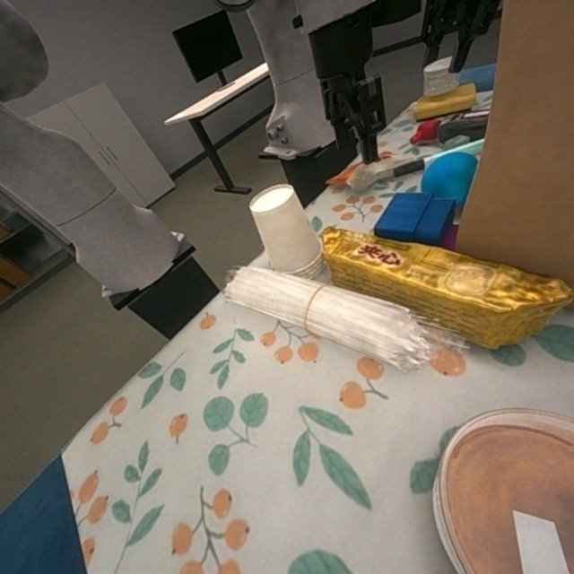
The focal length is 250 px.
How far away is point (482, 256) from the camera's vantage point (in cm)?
20.7

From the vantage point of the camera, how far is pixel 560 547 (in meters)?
0.089

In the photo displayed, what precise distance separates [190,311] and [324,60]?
18.00 inches

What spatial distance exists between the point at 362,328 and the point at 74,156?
0.436m

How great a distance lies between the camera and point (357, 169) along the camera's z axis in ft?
1.356

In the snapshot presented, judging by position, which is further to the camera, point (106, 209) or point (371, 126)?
point (106, 209)

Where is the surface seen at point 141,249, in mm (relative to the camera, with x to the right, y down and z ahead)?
(-246, -63, 428)

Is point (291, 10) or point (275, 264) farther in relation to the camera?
point (291, 10)

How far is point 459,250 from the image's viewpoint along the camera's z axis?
0.213m

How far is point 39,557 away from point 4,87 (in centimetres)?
50.1

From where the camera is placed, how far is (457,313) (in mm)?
189

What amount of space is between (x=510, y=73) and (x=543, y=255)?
12.2 cm

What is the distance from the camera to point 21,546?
225mm

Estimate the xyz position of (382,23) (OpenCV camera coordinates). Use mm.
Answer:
(117, -323, 311)

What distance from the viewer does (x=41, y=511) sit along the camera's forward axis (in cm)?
24.1

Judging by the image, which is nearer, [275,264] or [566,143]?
[566,143]

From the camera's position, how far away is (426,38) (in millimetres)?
471
